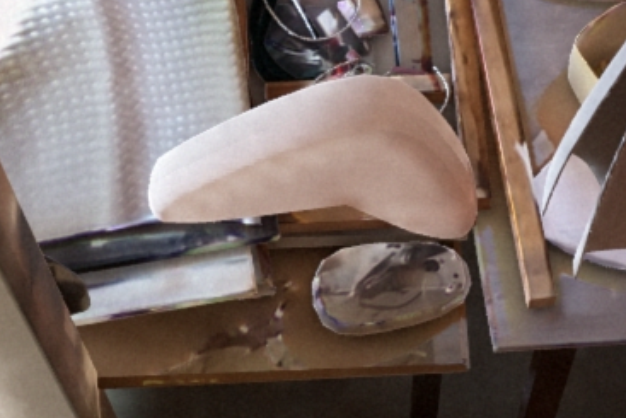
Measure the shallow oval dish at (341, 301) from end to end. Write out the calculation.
Physical size ≈ 18.3 cm
Edges: (314, 297), (468, 273)
Size in the image = √((468 - 314)² + (297 - 273)²) = 156 px
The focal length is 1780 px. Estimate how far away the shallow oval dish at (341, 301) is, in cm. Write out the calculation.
Distance = focal length · physical size / size in the image = 1780 · 18.3 / 156 = 208.8 cm
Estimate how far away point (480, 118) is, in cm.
212.6
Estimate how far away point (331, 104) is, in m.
1.435
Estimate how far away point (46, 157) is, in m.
2.091
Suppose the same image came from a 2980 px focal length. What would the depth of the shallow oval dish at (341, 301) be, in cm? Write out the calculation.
Distance = focal length · physical size / size in the image = 2980 · 18.3 / 156 = 349.6 cm
